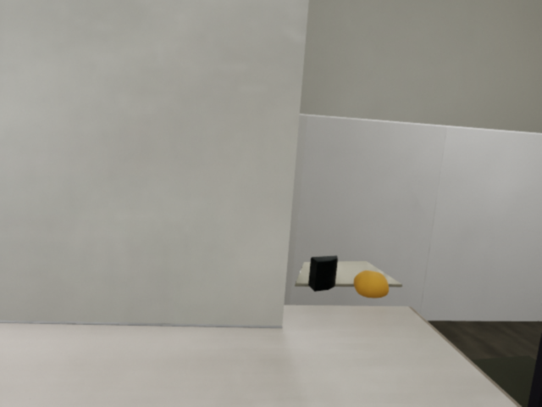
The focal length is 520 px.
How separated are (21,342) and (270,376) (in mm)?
148

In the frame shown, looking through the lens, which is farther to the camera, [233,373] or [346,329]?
[346,329]

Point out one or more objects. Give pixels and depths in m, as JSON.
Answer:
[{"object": "small black block", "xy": [328, 266], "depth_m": 0.426}]

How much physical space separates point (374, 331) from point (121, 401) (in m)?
0.180

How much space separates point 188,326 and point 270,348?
0.059 m

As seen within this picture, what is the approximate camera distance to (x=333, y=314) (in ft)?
1.263

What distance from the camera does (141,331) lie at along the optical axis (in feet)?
1.084

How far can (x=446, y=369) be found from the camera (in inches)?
12.38

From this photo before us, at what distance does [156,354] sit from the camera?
0.993 ft

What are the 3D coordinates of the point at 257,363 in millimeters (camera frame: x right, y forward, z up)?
(-8, 303, -93)

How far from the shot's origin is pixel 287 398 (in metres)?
0.269

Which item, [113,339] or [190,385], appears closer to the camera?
[190,385]

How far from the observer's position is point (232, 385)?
10.90 inches

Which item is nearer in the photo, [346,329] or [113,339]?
[113,339]

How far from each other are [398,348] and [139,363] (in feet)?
0.538

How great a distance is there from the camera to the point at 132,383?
0.888ft

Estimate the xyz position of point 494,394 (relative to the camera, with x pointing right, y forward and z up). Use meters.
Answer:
(0.125, 0.289, -0.107)

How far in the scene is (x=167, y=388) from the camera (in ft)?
0.881
